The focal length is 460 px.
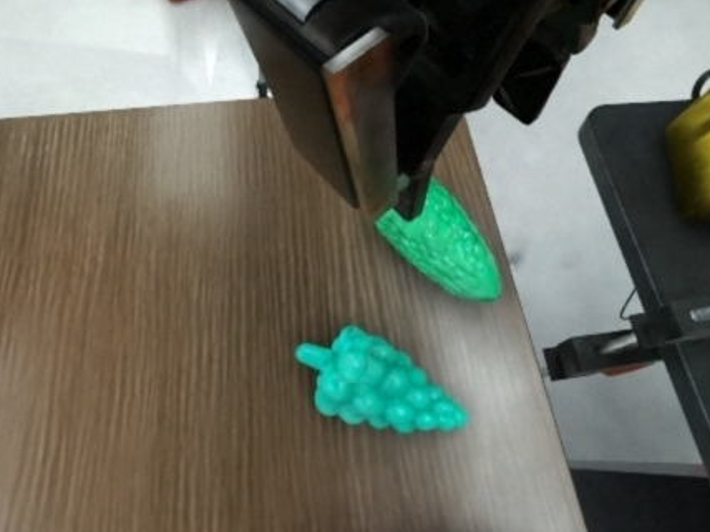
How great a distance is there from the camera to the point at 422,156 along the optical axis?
0.120m

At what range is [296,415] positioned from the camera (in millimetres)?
235

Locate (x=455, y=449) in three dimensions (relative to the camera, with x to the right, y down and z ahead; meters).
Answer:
(0.051, 0.088, 0.227)

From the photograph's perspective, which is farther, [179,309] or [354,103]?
[179,309]

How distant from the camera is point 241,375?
24.2 centimetres

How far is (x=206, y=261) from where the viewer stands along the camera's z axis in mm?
264

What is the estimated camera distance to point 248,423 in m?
0.234

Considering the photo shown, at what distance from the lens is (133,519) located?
222 mm

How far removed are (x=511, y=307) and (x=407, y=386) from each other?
83mm

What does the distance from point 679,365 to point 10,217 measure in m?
0.379

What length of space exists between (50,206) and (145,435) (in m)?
0.143

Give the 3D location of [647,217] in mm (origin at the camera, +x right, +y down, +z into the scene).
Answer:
(183, -31, 263)

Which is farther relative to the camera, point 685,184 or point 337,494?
point 685,184

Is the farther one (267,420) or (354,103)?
(267,420)

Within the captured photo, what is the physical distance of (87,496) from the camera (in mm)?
226

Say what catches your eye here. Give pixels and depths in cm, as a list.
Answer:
- teal grapes (387, 377): 20.9 cm

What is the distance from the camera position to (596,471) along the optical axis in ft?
1.627

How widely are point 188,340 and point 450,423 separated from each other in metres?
0.138
